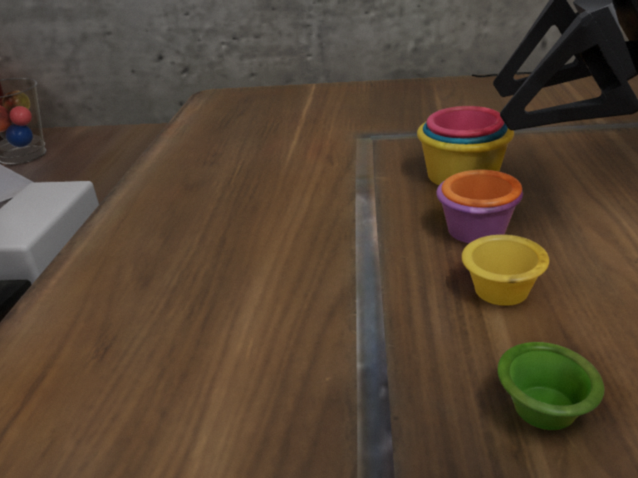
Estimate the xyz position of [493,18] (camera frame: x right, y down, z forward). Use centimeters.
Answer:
(24.2, -30.5, 83.7)

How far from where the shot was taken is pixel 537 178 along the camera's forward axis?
1.869 feet

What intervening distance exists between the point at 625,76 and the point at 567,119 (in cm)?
4.3

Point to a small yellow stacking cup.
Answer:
(516, 265)

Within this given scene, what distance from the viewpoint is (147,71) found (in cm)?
91.6

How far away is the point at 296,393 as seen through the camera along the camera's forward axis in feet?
1.14

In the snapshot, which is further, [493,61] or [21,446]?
[493,61]

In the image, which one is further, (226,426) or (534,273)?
(534,273)

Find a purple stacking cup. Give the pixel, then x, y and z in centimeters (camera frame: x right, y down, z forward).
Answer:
[465,227], at (11.3, -0.9, 46.5)

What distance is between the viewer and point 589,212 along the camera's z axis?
507 millimetres

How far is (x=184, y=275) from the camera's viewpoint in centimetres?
46.6

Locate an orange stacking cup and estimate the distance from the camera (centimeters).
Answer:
[493, 184], 48.9 centimeters

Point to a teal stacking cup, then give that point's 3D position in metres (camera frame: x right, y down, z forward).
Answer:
(497, 134), at (0.156, -0.092, 0.532)

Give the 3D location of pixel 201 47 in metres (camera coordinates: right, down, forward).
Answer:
(-0.173, -0.282, 0.891)

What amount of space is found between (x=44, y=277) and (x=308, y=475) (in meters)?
0.29

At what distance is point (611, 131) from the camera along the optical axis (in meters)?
0.66

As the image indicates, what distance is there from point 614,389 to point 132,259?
1.176ft

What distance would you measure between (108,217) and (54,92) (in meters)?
0.49

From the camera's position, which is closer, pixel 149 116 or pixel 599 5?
pixel 599 5

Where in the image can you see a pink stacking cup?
(441, 125)

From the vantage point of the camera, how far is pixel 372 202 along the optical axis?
0.55 m

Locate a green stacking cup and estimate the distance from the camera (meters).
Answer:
[529, 374], 0.334 meters

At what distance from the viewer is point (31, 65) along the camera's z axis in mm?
926
